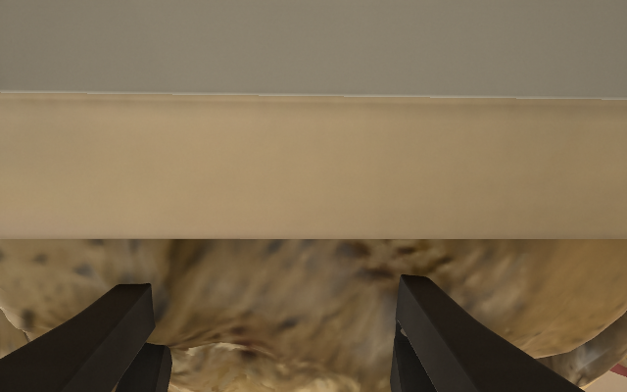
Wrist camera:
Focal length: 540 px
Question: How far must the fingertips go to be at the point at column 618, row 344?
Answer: It measures 4.1 inches.

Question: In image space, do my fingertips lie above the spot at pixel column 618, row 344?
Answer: Yes.

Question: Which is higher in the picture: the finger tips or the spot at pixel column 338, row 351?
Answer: In the picture, the finger tips appear higher than the spot at pixel column 338, row 351.

